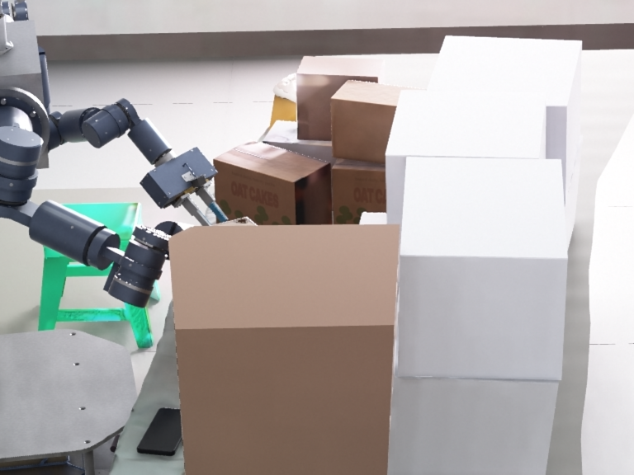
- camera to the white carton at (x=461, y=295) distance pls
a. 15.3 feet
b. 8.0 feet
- a.
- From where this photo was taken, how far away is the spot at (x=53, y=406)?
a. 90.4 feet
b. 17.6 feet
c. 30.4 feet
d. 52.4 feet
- b.
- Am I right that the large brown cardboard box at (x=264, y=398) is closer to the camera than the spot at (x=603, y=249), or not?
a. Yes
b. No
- a.
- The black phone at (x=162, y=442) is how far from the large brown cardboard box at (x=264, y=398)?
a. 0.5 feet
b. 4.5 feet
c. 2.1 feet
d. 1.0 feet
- c.
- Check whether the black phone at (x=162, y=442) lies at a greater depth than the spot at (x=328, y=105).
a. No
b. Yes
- a.
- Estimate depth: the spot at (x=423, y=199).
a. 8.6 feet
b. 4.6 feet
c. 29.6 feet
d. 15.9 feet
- d.
